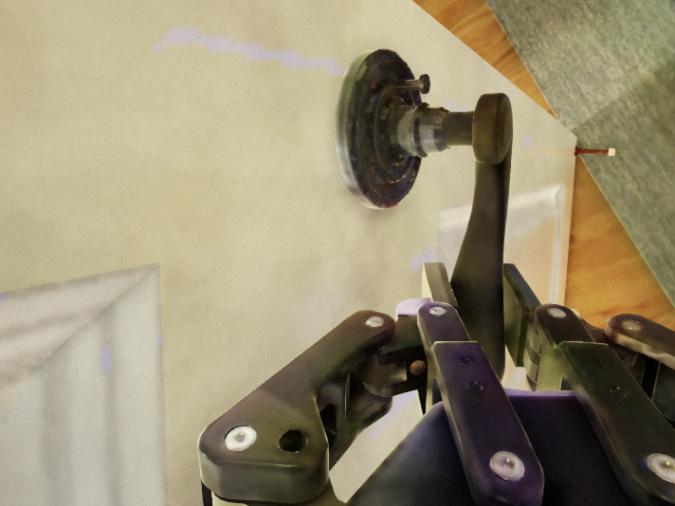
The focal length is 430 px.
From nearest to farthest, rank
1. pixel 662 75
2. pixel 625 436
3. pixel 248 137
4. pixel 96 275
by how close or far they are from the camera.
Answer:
pixel 625 436
pixel 96 275
pixel 248 137
pixel 662 75

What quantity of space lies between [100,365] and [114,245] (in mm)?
28

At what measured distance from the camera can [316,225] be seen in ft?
0.50

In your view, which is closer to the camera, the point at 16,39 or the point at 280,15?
the point at 16,39

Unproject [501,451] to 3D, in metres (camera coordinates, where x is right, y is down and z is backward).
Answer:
(0.027, 0.032, -0.071)

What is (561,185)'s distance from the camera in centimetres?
72.2

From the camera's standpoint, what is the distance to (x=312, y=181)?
147 mm

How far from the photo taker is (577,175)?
35.75 inches

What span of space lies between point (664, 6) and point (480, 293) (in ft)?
3.28

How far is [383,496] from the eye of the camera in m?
0.07

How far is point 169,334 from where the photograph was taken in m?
0.11

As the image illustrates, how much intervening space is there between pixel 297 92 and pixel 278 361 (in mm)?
86

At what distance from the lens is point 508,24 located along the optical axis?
93.1 cm

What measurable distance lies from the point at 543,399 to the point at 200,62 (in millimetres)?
111

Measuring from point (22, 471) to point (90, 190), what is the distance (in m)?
0.06

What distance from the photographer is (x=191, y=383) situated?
11.8 cm

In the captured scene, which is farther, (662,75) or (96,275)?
(662,75)

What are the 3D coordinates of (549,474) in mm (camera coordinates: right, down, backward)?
(37, 38, -74)

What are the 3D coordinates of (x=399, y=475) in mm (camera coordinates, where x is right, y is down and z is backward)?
(11, 38, -77)

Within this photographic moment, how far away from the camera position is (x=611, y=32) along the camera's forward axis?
81.5cm

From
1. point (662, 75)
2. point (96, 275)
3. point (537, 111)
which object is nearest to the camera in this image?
point (96, 275)

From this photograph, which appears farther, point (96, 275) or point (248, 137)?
point (248, 137)

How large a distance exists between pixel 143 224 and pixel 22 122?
0.095 feet
